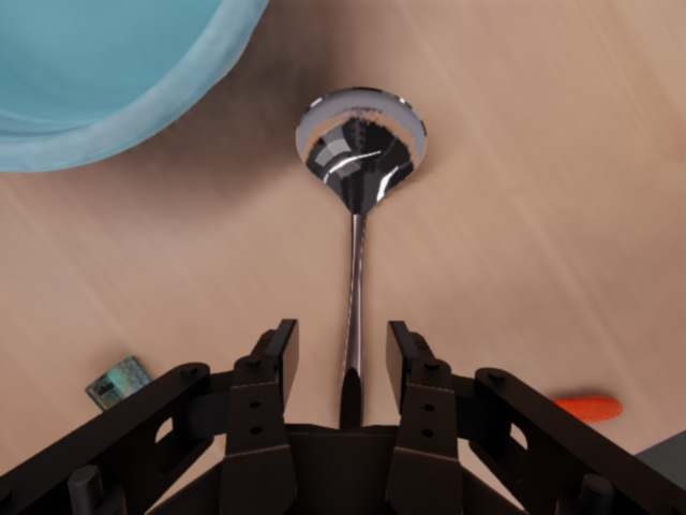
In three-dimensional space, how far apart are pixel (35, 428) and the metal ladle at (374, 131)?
Around 34.6 cm.
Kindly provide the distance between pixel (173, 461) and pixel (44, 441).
Roughly 28.3 cm.
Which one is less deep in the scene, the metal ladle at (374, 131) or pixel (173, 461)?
Pixel (173, 461) is closer to the camera.
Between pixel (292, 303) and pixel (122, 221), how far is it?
~13.1 cm
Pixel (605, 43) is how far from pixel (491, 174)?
Close to 9.5 cm.
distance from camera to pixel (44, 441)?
It's 28.3 cm away.
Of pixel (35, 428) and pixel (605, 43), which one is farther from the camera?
Pixel (35, 428), by depth.
